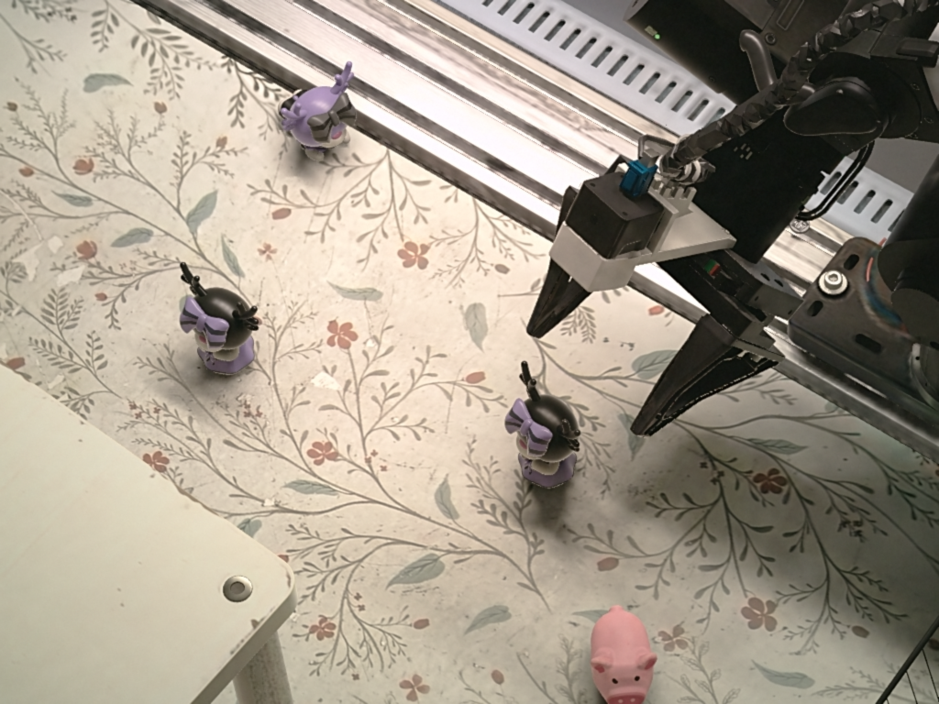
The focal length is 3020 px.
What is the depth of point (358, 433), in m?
1.597
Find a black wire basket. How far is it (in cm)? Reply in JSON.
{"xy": [912, 656], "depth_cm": 114.0}
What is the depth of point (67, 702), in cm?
113.7
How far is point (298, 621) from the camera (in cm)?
153.9
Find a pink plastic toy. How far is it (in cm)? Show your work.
Location: (634, 656)
Opposite edges: (590, 654), (656, 654)
Size in the image = 656 − 590 = 66 px
Actual size ≈ 3.4 cm
Depth = focal length × actual size / size in the image = 3020 × 3.4 / 66 = 155.6 cm
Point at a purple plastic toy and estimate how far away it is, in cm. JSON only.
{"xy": [319, 126], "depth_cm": 165.7}
